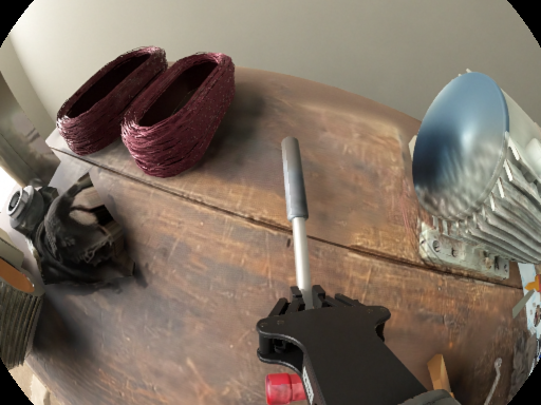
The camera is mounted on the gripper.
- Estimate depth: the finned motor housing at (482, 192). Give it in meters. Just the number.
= 0.149
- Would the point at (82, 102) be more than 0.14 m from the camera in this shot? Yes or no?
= Yes
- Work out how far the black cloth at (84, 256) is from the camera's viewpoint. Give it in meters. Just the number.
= 0.173
